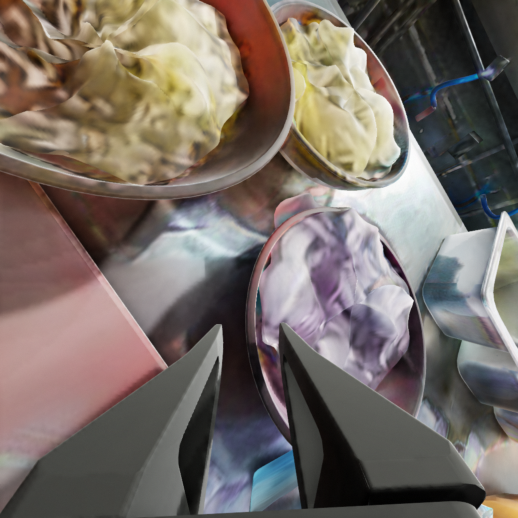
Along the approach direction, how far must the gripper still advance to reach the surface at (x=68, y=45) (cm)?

5.8

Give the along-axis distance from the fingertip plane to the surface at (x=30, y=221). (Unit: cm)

1.2

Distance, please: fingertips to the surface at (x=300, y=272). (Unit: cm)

5.6

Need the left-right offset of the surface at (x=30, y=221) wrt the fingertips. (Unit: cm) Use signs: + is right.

-9.6

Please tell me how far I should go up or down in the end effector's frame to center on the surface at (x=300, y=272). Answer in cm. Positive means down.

-1.2

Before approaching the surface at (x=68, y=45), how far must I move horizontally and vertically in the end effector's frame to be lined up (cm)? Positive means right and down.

(-8.8, -13.2)

